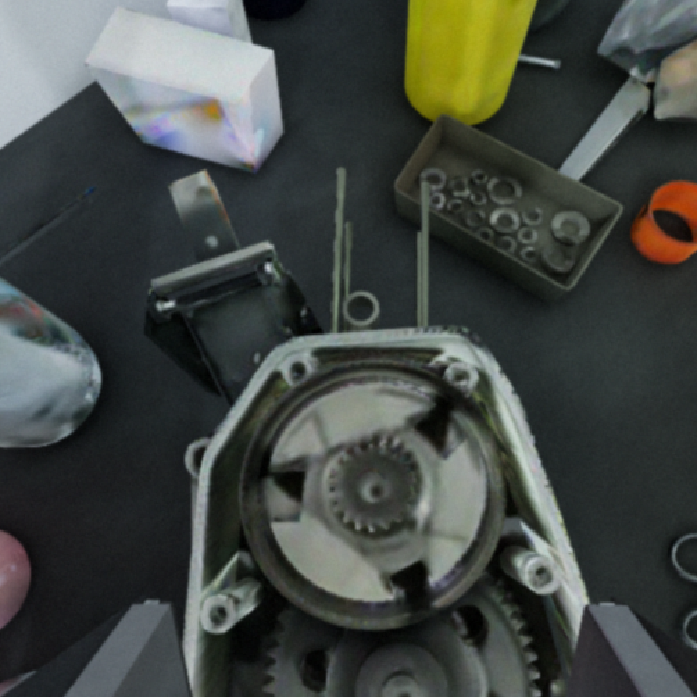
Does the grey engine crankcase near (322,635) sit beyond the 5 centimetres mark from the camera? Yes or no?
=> Yes
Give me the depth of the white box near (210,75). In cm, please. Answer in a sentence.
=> From where the picture was taken, the white box near (210,75) is about 32.5 centimetres away.
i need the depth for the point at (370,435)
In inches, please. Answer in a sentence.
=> From the lens, the point at (370,435) is about 5.3 inches away.
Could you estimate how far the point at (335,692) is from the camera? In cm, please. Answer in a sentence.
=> The point at (335,692) lies at roughly 11.9 centimetres from the camera.
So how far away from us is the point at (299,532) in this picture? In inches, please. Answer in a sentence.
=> The camera sees the point at (299,532) at a depth of 5.0 inches.
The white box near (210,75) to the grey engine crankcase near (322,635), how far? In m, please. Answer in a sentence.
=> The Euclidean distance from the white box near (210,75) to the grey engine crankcase near (322,635) measures 0.337 metres.
